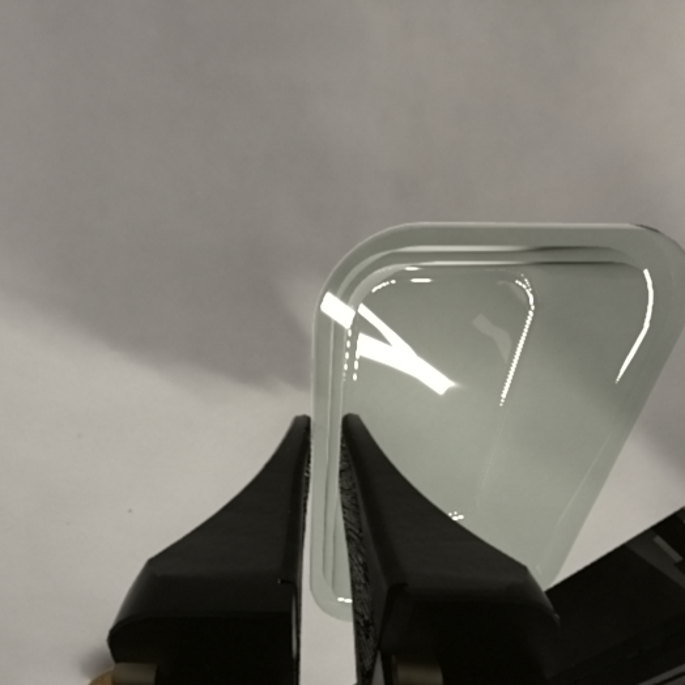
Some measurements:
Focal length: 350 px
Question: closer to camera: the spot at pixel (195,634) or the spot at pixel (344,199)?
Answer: The spot at pixel (195,634) is closer.

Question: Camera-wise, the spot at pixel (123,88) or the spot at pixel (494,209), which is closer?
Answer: Looks like the spot at pixel (123,88).

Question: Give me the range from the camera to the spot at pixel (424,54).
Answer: 4.3 inches.

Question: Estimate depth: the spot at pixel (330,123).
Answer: The spot at pixel (330,123) sits about 4.4 inches away.

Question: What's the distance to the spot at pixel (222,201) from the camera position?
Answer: 4.5 inches from the camera.

